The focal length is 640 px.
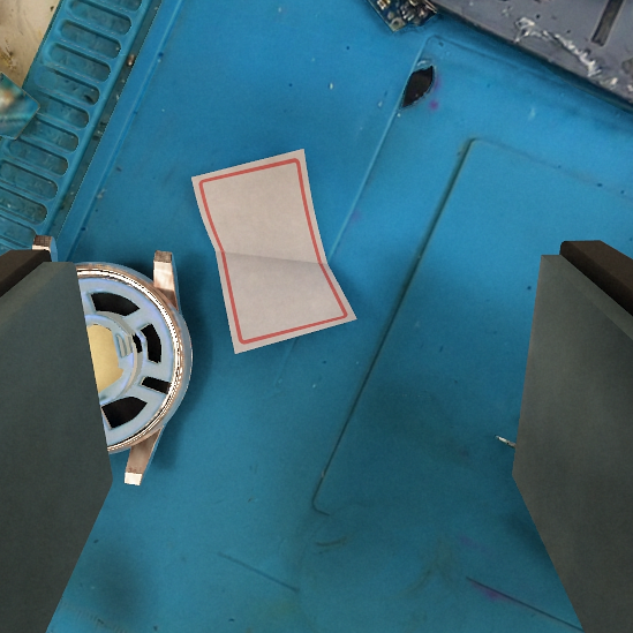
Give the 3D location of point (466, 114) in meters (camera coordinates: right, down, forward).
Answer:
(0.036, -0.048, 0.152)

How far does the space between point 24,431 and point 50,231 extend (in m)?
0.115

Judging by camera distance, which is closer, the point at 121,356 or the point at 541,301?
the point at 541,301

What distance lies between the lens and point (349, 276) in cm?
15.2

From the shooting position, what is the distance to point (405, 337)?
0.494 ft

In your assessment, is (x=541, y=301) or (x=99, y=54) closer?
(x=541, y=301)

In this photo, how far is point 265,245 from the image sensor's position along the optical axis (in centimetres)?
15.1

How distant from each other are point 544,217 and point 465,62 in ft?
0.137

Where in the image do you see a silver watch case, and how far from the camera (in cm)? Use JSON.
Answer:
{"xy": [141, 447], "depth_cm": 14.4}

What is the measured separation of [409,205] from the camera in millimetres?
152

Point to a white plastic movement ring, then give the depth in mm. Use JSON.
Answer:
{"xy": [134, 386], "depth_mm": 142}

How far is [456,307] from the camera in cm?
15.0

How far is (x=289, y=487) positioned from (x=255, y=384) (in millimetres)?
26

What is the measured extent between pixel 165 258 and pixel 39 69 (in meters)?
0.061

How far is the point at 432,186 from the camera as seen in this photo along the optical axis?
15.2 cm

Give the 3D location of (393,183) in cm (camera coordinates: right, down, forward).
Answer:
(1.9, -3.2, 15.2)

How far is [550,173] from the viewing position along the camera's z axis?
5.92 inches

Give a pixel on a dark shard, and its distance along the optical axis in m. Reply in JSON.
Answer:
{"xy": [416, 91], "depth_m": 0.151}

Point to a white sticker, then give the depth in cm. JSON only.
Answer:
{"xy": [280, 216], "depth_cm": 15.1}

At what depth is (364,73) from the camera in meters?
0.153
